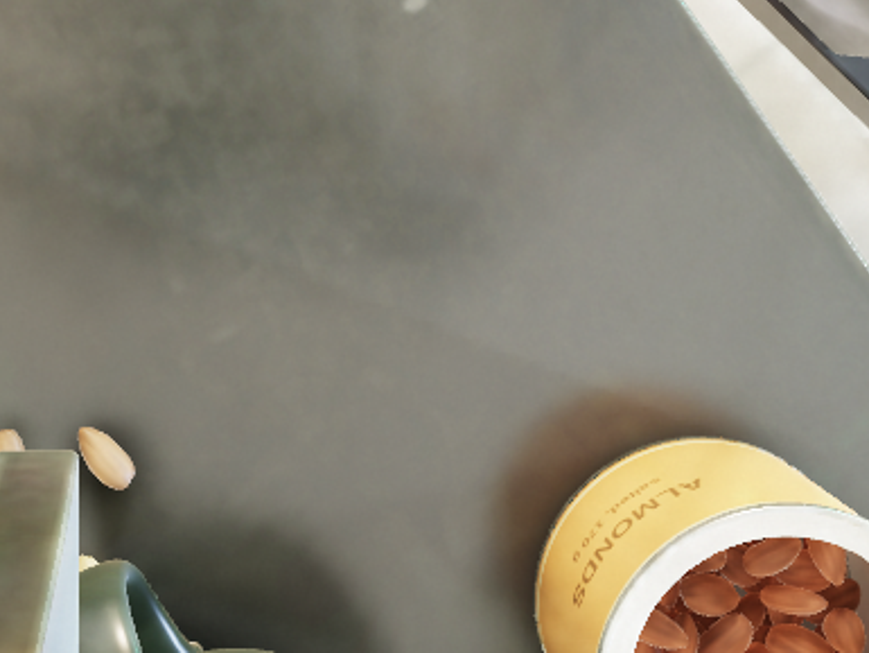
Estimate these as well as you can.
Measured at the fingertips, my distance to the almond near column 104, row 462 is 27.5 cm.
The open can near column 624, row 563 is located 24.6 cm from the end effector's fingertips.
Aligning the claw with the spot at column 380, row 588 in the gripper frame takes 1.7 cm right and 14.9 cm down.
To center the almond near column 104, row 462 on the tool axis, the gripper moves 5.4 cm left and 11.1 cm down.
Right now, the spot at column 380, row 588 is 29.0 cm from the gripper tips.
